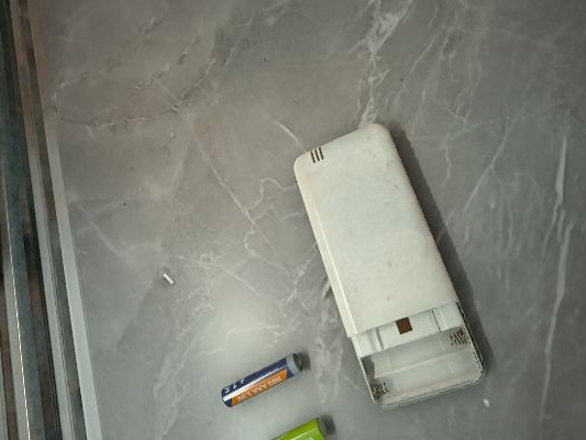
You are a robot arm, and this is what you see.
depth at the surface at (557, 321) (cm): 20.5
direct distance the white remote control at (394, 309)–the surface at (522, 4) (cm): 16.9
the surface at (140, 168) vs the surface at (390, 62) depth delta (cm): 4.2
